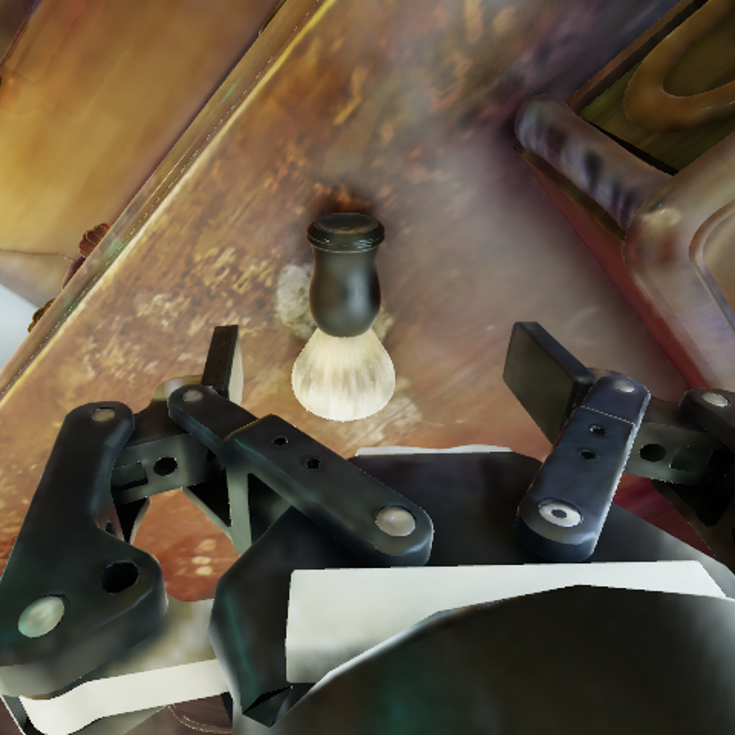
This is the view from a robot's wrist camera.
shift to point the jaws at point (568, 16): 8.8 centimetres right, 9.8 centimetres up
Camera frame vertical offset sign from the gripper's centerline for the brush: down
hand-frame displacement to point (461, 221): 6.1 centimetres right, 1.4 centimetres up, 9.8 centimetres forward
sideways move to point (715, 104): 10.6 centimetres right
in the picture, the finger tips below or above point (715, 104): below
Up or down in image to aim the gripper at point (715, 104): up
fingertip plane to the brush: 7.1 centimetres
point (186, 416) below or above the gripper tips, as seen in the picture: below
